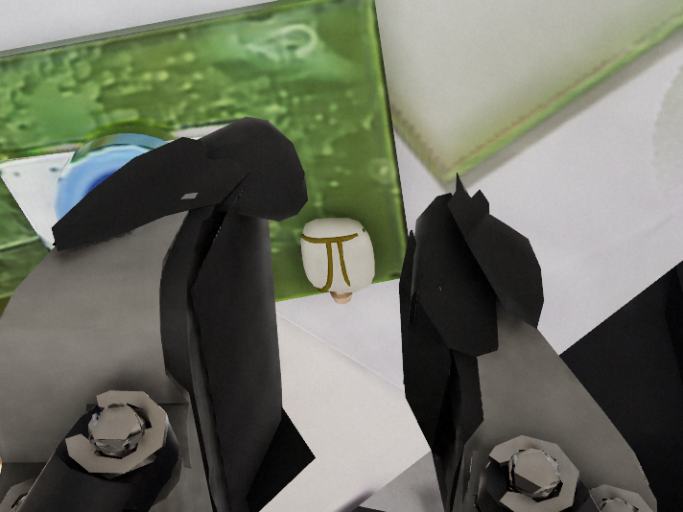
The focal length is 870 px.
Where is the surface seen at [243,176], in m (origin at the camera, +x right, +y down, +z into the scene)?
(-0.011, -0.009, 0.094)

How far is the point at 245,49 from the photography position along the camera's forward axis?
0.151m

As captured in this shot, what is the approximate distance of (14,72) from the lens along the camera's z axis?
0.505 ft

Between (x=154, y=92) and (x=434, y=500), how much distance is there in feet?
2.198

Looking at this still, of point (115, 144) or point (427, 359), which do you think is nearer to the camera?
point (427, 359)

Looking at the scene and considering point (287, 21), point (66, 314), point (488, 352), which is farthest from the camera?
point (287, 21)

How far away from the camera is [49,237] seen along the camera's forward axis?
6.74 inches

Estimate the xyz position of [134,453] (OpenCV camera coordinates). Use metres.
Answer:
(-0.018, 0.017, 0.076)

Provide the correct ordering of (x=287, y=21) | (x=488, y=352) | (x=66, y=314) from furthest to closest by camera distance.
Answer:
(x=287, y=21)
(x=488, y=352)
(x=66, y=314)

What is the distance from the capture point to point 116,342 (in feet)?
0.273

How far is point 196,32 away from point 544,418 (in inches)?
3.55

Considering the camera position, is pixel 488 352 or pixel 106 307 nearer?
pixel 106 307

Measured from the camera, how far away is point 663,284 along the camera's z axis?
0.712 m

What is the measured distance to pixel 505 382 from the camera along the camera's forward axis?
0.101 metres

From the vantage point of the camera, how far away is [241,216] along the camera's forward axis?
3.70 inches

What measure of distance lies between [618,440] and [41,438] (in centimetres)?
6.2

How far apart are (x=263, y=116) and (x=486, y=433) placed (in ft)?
0.273

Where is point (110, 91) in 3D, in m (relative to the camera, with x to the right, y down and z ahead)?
(-0.041, -0.029, 0.156)

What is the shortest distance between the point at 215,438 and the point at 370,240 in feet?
0.252

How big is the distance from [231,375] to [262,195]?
0.077 ft

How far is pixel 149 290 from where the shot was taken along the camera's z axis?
8.4 centimetres

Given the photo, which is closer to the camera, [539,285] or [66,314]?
[66,314]

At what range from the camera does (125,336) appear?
8.3 cm
